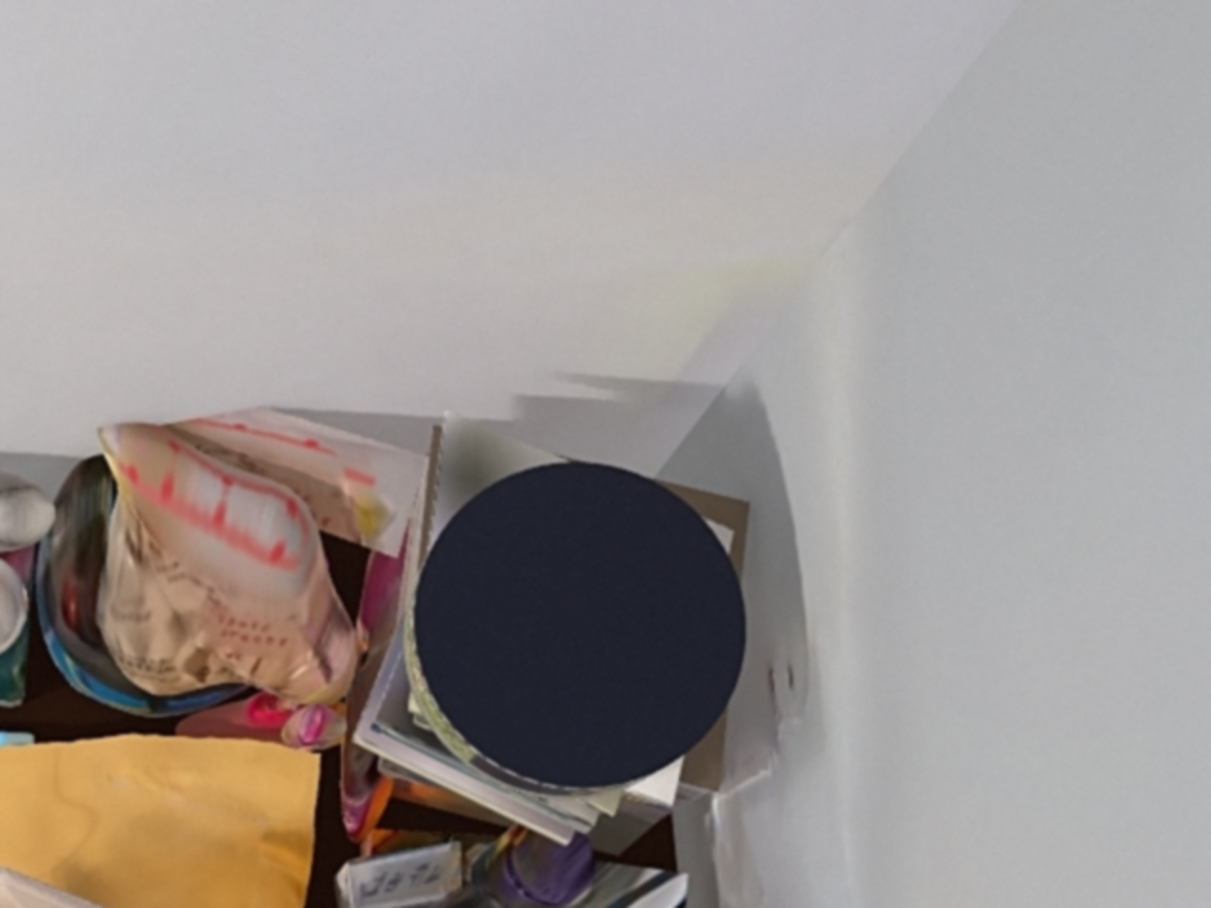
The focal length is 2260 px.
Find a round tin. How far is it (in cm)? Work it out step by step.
Position in the image: (565, 573)
Endpoints: (452, 753), (693, 511)
Size in the image = √((693 - 452)² + (753 - 511)²) = 342 px
Actual size ≈ 26.8 cm
Depth = focal length × actual size / size in the image = 2260 × 26.8 / 342 = 177.1 cm
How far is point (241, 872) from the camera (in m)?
2.07
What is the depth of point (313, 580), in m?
1.95
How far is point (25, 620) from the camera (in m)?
2.04
